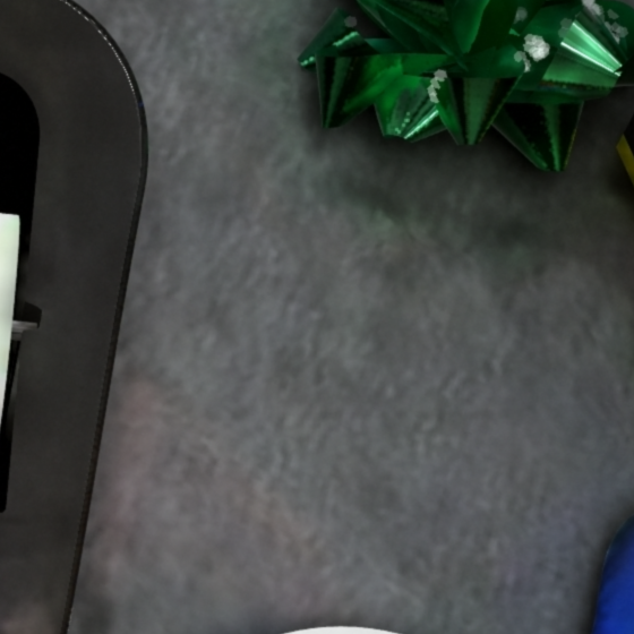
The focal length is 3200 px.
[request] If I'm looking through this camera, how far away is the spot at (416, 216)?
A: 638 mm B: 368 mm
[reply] A: 638 mm
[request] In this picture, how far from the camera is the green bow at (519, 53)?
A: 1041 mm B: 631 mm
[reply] B: 631 mm
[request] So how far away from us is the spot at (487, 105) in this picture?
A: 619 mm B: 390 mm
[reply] A: 619 mm
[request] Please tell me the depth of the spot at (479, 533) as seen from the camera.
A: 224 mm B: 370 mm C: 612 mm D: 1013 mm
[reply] C: 612 mm
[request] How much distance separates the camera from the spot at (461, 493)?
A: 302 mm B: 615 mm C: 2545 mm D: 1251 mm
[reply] B: 615 mm
